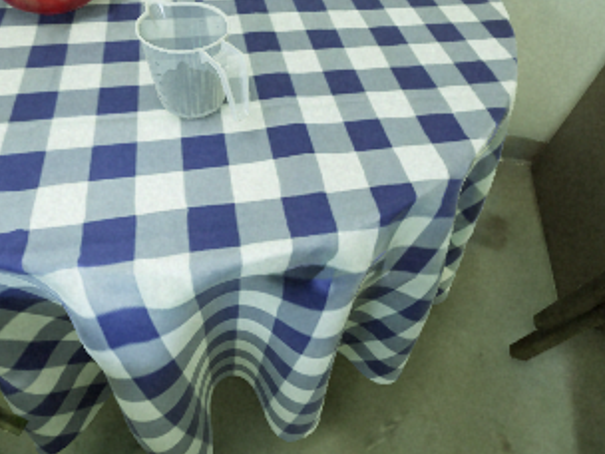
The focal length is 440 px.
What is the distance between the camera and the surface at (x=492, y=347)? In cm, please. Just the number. 111.8
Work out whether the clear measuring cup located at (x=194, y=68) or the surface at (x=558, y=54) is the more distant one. surface at (x=558, y=54)
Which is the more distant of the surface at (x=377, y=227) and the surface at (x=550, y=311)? surface at (x=550, y=311)
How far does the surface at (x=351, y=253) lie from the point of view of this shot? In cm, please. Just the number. 37.8
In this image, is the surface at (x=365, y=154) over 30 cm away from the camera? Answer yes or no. Yes.
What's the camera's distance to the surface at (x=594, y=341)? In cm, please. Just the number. 114.9
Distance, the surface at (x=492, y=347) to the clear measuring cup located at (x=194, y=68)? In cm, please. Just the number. 102.4
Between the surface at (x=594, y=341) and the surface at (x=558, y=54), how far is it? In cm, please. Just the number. 74.8
